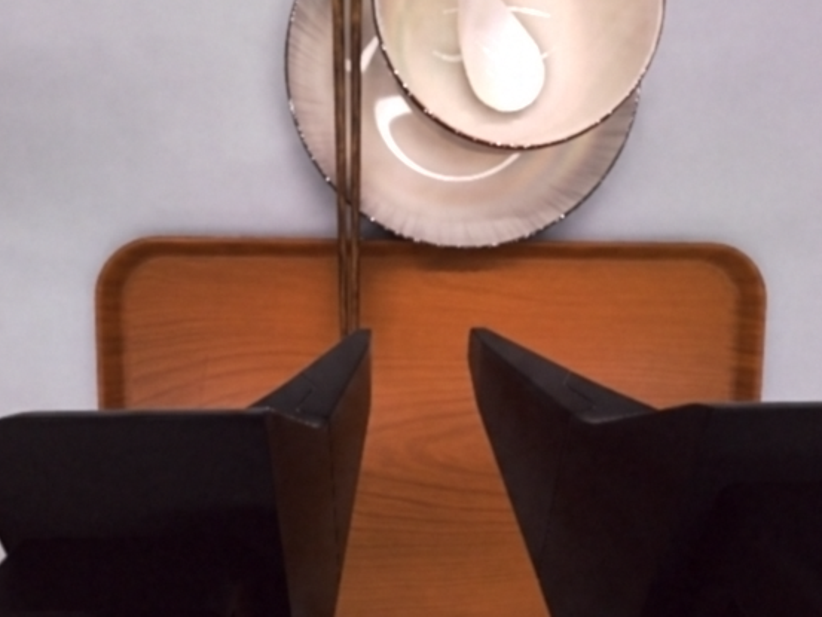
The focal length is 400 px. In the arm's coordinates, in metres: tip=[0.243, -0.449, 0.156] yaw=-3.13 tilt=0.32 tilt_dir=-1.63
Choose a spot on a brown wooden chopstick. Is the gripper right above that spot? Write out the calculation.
Brown wooden chopstick: at (338, 54)
Where the gripper would land: (397, 309)
Gap right in the image ~ -0.029 m
Gap up in the image ~ 0.124 m
Image right, in the arm's axes = (cos(yaw), sin(yaw)) = (cos(-3.13), sin(-3.13)) = (-1.000, -0.012)
Image up, in the arm's axes = (-sin(yaw), cos(yaw)) = (0.012, -1.000)
Move = gap right * image right + gap up * image up = -0.029 * (-1.000, -0.012) + 0.124 * (0.012, -1.000) = (0.030, -0.124) m
Target = tip + move = (0.243, -0.449) + (0.030, -0.124) = (0.273, -0.573) m
Length of the move = sqrt(0.030**2 + (-0.124)**2) = 0.128 m
Lined up (within 0.02 m)? 0.128 >= 0.02, so no
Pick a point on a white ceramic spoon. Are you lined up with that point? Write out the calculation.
White ceramic spoon: at (510, 73)
Where the gripper would land: (397, 309)
Gap right in the image ~ 0.060 m
Gap up in the image ~ 0.125 m
Image right, in the arm's axes = (cos(yaw), sin(yaw)) = (cos(-3.13), sin(-3.13)) = (-1.000, -0.012)
Image up, in the arm's axes = (-sin(yaw), cos(yaw)) = (0.012, -1.000)
Move = gap right * image right + gap up * image up = 0.060 * (-1.000, -0.012) + 0.125 * (0.012, -1.000) = (-0.058, -0.126) m
Target = tip + move = (0.243, -0.449) + (-0.058, -0.126) = (0.185, -0.575) m
Length of the move = sqrt((-0.058)**2 + (-0.126)**2) = 0.139 m
Lined up (within 0.02 m)? 0.139 >= 0.02, so no
